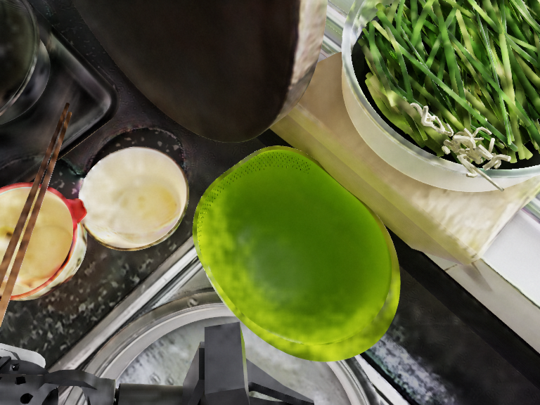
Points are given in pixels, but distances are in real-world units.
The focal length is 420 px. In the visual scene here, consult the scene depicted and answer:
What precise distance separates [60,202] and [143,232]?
9.8 centimetres

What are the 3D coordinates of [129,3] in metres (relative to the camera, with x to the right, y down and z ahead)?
(-0.146, -0.206, 0.435)

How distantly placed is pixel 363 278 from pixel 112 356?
28.5cm

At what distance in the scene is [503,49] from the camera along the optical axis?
0.331m

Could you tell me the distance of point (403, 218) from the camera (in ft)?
1.303

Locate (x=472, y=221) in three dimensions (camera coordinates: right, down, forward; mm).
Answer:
(172, 16, 356)

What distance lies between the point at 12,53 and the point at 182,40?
233mm

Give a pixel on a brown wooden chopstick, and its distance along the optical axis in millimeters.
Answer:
(19, 259), 422 millimeters

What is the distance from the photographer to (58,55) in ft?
1.933

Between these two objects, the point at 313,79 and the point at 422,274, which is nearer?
the point at 313,79

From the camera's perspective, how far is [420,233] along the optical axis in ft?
1.291

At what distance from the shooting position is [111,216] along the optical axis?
1.640ft

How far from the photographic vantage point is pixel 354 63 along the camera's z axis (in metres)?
0.377

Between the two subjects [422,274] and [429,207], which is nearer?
[429,207]

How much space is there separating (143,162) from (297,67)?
250 millimetres

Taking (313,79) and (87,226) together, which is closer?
(313,79)

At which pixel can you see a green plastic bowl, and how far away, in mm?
(337, 270), 482 mm

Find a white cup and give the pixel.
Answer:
[113,190]

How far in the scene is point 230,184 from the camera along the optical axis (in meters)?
0.462

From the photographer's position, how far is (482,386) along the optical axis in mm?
451
